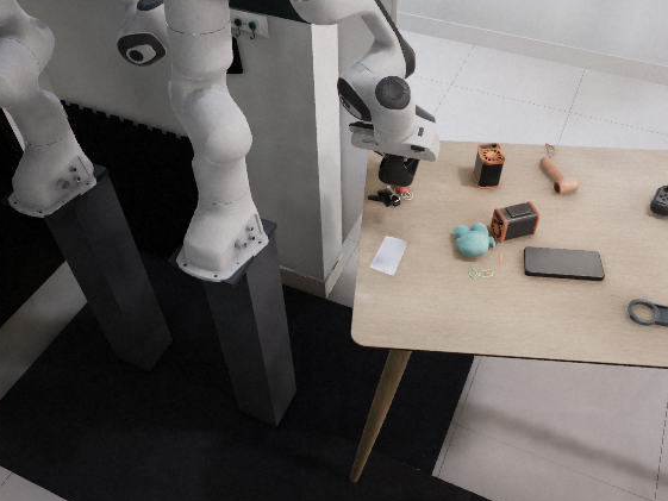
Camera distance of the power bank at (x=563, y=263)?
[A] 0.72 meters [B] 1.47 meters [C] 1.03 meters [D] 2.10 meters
B
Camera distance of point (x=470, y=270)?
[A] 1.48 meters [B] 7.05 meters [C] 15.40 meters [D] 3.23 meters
A
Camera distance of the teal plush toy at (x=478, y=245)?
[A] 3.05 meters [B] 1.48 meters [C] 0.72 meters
B
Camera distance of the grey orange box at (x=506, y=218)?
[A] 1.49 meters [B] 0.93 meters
A
